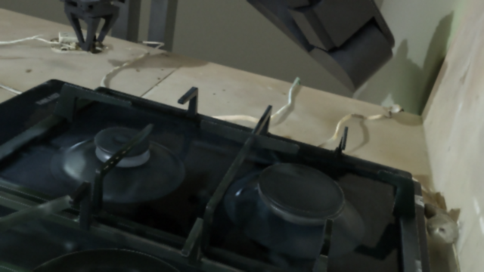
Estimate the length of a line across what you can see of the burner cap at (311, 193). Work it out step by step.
True span ~ 9.1 cm
Edges: (259, 176), (343, 204)
Apparent span = sqrt((343 - 259)**2 + (204 - 176)**2) = 89 px
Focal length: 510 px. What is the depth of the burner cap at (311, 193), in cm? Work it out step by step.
Depth = focal length * true span / apparent span = 510 * 9.1 / 89 = 52.1 cm
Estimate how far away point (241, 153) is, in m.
0.54
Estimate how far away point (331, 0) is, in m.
0.77
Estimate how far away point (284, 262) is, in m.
0.47
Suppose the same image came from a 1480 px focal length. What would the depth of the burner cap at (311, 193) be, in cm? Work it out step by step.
Depth = focal length * true span / apparent span = 1480 * 9.1 / 89 = 151.3 cm
